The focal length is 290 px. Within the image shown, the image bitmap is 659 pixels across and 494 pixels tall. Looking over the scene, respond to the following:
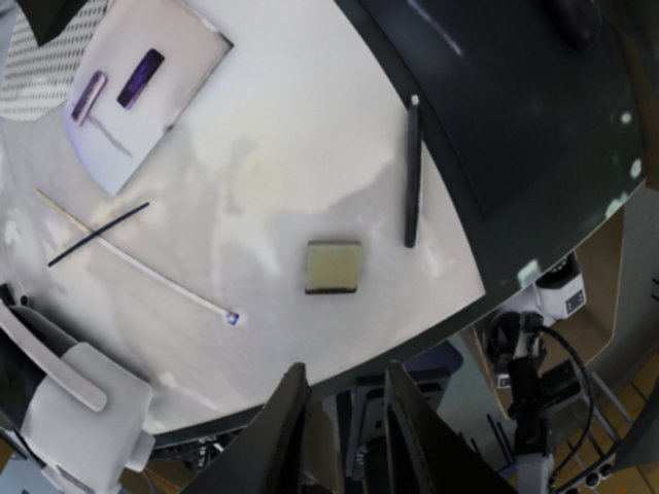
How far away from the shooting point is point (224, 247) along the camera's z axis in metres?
0.174

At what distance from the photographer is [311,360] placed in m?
0.214

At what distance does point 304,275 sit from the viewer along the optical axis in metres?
0.184

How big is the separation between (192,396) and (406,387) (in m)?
0.248

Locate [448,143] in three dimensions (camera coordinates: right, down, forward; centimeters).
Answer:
(7.2, -6.3, 15.5)

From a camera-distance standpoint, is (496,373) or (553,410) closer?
(553,410)

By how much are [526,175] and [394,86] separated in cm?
10.9

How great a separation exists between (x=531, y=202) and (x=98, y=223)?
31.9 cm

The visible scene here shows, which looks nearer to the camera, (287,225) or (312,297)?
(287,225)

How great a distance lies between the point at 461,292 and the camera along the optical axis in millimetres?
196

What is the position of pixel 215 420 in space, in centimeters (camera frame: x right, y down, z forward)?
(-12.2, 18.6, 25.0)

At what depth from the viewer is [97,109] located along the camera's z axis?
0.125 meters

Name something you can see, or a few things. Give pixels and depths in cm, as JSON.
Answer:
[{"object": "dark purple block", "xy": [149, 60], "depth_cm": 11.6}, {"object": "small purple block", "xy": [91, 96], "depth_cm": 11.8}, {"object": "black pen", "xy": [415, 214], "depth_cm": 16.1}, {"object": "small yellow block", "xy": [336, 274], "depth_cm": 17.6}, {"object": "long thin white stick", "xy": [107, 244], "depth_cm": 16.6}]

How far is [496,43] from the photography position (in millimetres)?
126

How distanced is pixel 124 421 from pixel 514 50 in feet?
1.269

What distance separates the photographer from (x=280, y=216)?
0.551ft

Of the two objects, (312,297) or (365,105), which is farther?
(312,297)

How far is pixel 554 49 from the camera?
12.3 centimetres
